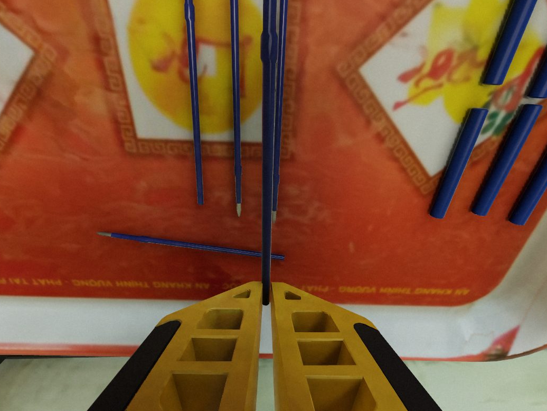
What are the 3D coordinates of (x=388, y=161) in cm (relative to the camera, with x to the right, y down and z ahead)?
(5.8, -2.2, 12.4)

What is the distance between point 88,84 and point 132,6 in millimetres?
38

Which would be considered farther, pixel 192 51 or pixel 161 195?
pixel 161 195

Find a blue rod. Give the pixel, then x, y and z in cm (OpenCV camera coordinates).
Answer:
(501, 165), at (11.0, -1.9, 12.0)

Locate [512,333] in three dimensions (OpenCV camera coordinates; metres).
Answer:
(0.155, 0.083, 0.162)

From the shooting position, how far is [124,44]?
0.328 feet

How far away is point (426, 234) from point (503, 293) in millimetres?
80

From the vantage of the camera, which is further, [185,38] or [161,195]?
[161,195]

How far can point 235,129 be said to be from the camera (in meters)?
0.113

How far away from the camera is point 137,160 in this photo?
122 mm

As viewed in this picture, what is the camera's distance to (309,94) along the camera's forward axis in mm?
110

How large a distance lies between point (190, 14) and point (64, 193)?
0.109m

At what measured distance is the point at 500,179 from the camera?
0.122m

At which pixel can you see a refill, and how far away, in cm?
[269, 88], 5.7 cm

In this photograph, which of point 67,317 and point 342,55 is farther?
point 67,317

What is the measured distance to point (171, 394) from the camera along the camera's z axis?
0.047m

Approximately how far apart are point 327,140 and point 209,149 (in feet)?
0.187

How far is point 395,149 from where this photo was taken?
4.79 inches

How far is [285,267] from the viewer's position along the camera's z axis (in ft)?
0.509
